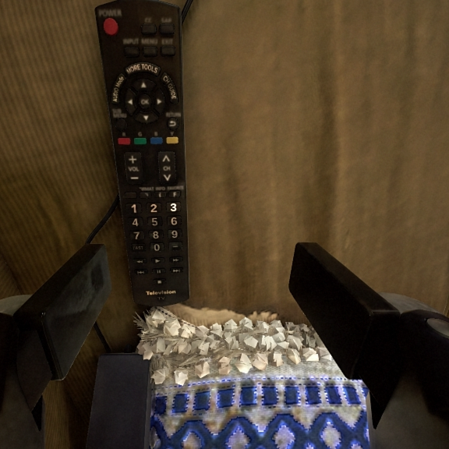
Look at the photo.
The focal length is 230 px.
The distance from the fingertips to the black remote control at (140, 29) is 14 cm.
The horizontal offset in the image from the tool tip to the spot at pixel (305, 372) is 11 cm to the right.
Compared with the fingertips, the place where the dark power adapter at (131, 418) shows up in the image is lower.
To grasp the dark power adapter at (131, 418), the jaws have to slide left.
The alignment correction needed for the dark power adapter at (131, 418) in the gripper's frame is 5 cm to the left and 18 cm down.
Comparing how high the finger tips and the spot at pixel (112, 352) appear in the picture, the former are higher.
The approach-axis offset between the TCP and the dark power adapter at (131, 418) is 4 cm.
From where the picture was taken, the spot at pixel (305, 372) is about 23 cm away.
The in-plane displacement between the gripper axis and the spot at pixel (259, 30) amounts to 5 cm to the right and 12 cm up.
